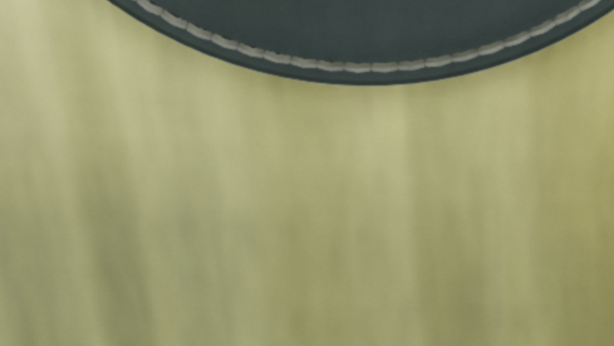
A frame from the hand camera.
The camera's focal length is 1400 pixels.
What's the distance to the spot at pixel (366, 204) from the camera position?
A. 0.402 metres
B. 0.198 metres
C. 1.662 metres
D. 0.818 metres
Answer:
B.
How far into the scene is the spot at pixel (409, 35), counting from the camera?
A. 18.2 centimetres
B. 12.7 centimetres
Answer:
A.
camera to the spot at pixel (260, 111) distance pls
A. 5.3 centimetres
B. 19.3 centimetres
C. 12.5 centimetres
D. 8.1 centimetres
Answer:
B.
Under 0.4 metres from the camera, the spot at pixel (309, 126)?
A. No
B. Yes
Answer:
B.
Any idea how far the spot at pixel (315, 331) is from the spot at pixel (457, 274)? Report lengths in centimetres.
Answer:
2.3 centimetres
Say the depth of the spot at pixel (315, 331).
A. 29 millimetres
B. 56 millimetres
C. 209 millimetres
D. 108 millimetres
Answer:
C.
